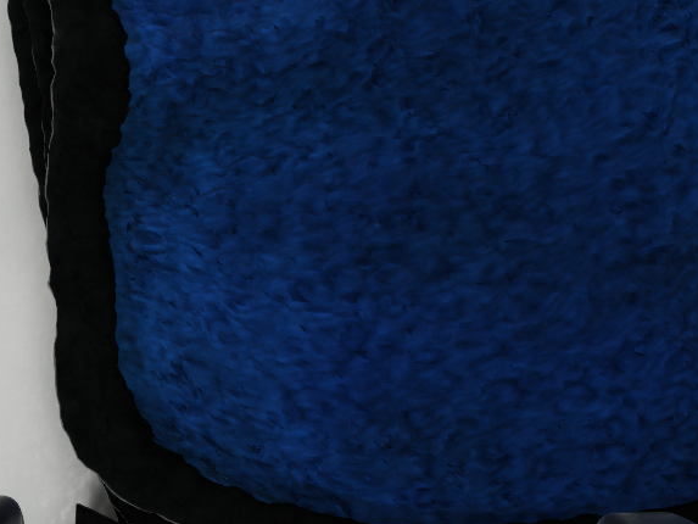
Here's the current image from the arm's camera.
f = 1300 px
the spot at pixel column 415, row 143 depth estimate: 174 mm
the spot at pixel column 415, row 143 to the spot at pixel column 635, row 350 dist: 40 mm
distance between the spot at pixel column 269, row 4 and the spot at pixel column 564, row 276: 53 mm
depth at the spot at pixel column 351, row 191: 173 mm
